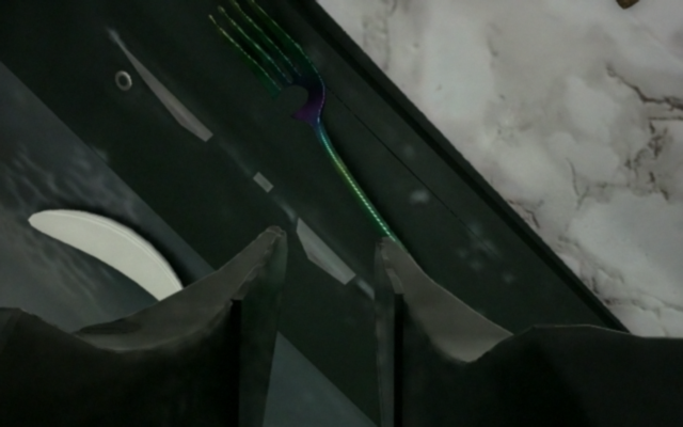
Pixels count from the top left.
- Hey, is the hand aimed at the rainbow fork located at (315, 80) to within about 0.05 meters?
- Yes.
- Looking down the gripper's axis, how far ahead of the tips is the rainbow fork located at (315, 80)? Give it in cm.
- ~9.6 centimeters.
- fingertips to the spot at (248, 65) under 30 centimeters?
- Yes.
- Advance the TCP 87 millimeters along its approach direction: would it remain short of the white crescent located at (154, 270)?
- No.
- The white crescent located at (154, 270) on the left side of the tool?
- Yes.
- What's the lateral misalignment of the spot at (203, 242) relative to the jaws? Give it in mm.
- Left 74 millimeters.
